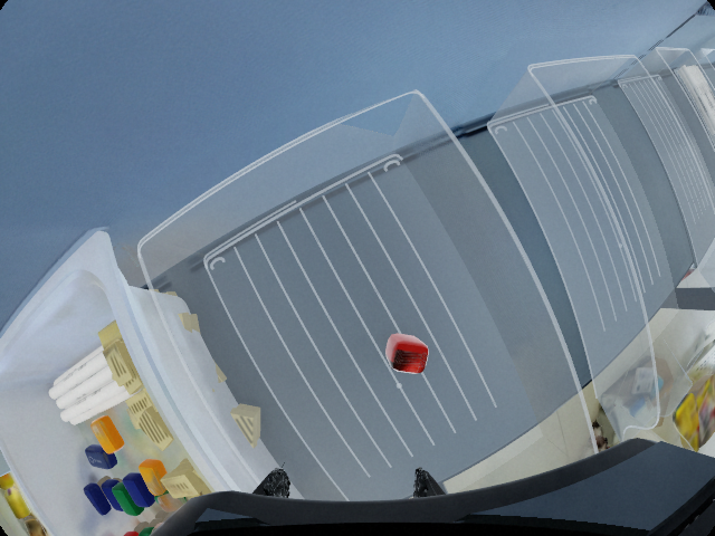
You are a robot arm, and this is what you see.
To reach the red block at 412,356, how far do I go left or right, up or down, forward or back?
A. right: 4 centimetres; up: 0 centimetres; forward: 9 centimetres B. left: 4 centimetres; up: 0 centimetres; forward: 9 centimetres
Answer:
A
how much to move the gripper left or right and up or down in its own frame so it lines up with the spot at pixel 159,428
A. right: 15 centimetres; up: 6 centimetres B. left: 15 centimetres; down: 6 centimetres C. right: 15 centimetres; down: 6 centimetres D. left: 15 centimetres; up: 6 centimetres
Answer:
B
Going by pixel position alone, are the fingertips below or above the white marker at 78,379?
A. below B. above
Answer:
A
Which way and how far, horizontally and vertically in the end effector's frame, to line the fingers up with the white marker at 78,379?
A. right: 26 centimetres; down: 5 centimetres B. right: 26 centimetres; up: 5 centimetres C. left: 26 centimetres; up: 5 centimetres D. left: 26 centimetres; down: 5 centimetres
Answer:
D
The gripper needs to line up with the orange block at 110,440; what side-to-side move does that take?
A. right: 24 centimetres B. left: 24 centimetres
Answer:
B
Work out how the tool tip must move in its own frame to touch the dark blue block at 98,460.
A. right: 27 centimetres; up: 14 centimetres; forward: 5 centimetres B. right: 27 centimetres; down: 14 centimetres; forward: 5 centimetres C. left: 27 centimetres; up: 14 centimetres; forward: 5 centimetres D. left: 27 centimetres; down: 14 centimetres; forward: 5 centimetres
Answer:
D
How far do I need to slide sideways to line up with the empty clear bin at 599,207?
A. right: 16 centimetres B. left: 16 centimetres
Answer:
A
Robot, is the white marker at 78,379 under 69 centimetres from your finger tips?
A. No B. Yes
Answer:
B
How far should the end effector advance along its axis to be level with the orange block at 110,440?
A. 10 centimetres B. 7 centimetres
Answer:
B
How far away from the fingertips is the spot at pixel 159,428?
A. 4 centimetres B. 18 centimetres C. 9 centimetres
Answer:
B
